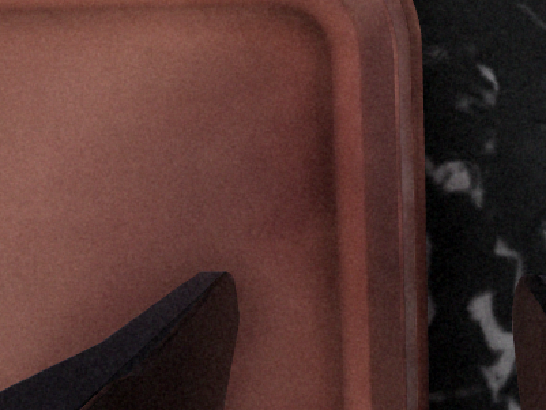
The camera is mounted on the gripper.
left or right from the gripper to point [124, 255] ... left
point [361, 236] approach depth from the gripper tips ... 0.006m
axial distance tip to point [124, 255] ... 0.013m
